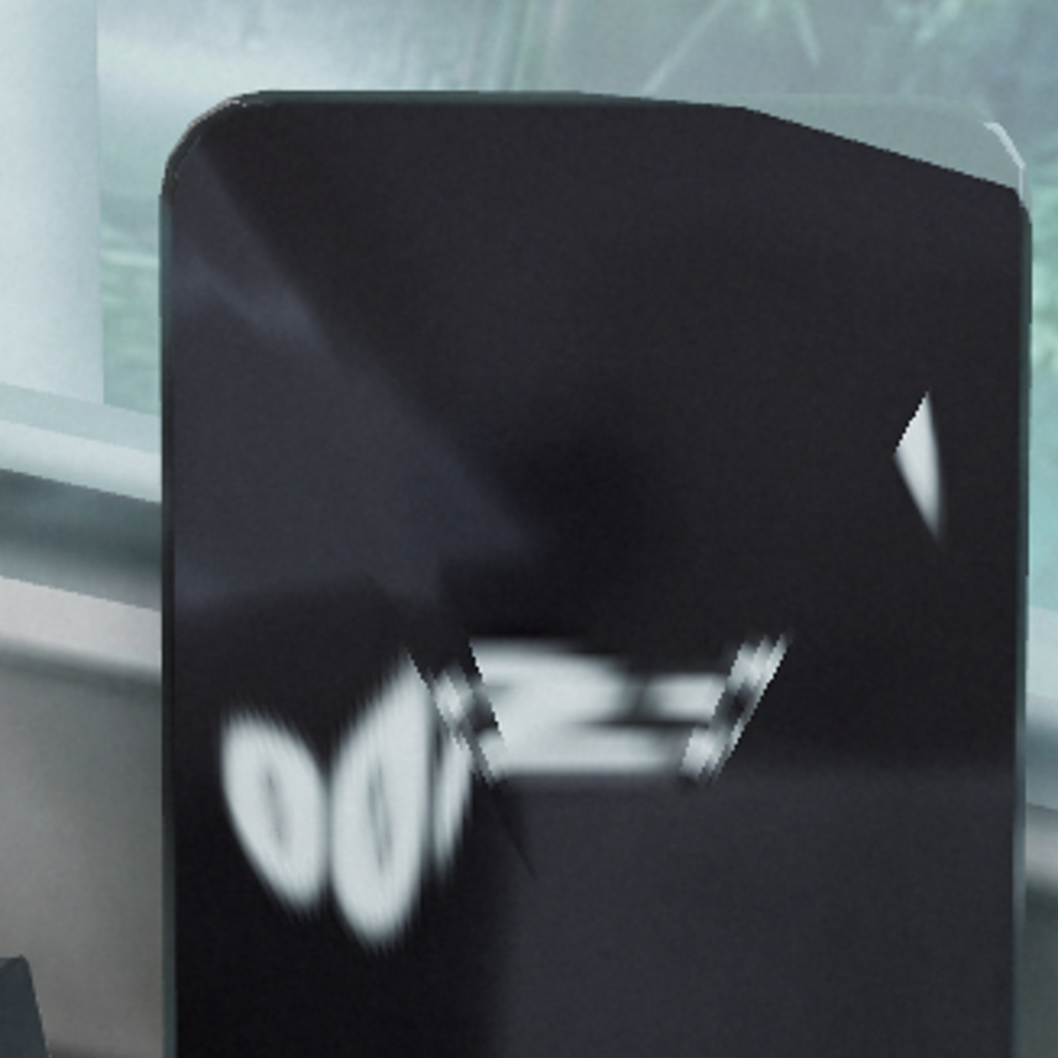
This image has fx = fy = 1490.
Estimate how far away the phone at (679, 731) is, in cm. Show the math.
Actual span: about 7.1 cm
Opposite edges: (161, 731), (1025, 731)
Span in the image = 1025 - 161 = 864 px
Distance from the camera = focal length * actual span / span in the image = 1490 * 7.1 / 864 = 12.2 cm
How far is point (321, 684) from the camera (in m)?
0.122
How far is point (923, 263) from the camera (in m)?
0.122
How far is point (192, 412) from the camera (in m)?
0.121
